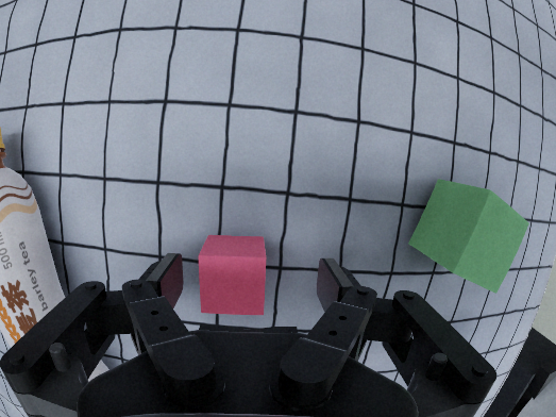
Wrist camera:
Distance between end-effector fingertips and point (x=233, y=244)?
1.8 centimetres
